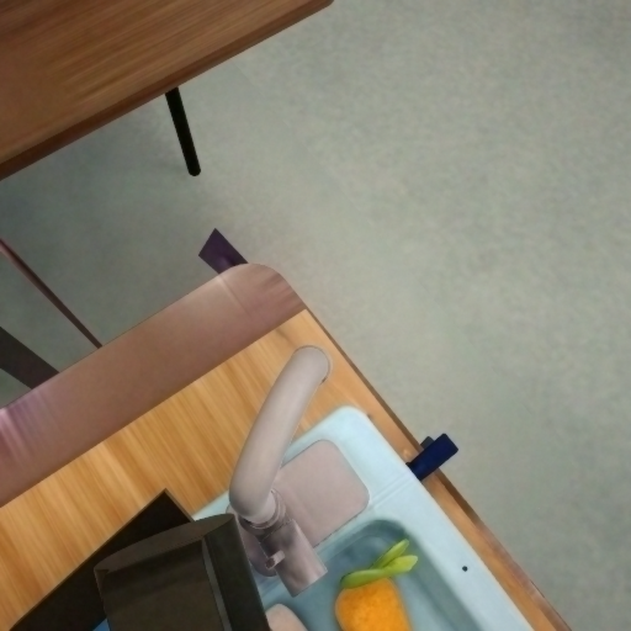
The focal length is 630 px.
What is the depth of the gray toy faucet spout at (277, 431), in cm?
28.8
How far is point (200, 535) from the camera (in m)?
0.234
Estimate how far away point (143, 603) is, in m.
0.208
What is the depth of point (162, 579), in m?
0.211
